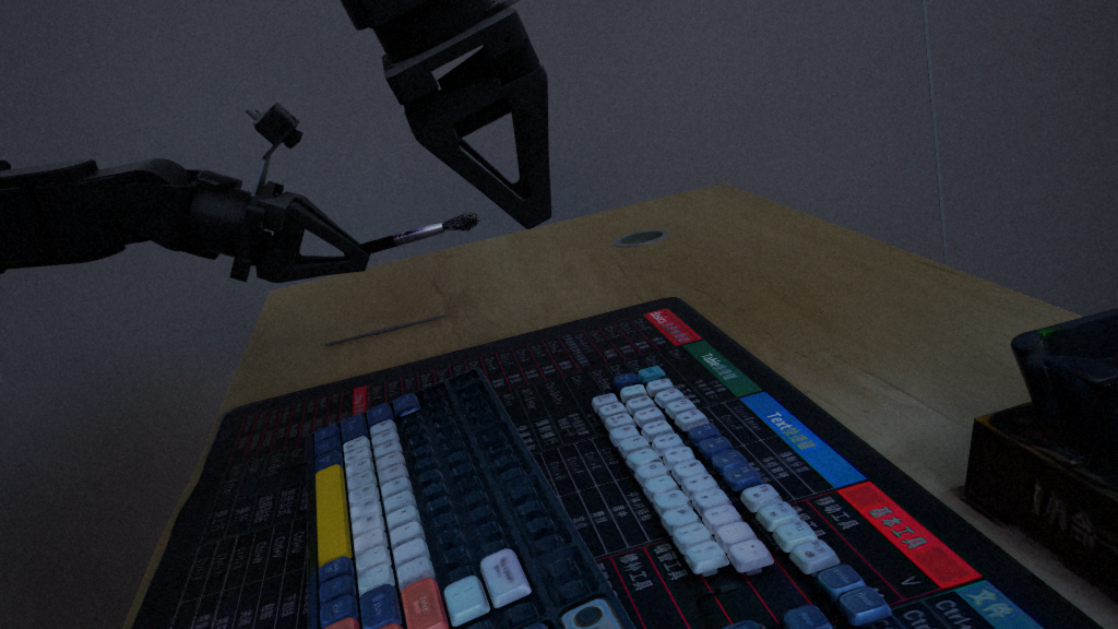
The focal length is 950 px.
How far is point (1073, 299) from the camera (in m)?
1.832
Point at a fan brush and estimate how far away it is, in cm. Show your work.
Pixel: (404, 236)
Opposite edges: (364, 251), (479, 218)
Size in the image = √((479 − 364)² + (251 − 218)²) = 120 px
Real size ≈ 10.3 cm
Depth = focal length × real size ÷ size in the image = 950 × 10.3 ÷ 120 = 81.5 cm
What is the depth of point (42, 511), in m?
1.567
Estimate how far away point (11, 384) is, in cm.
150.6
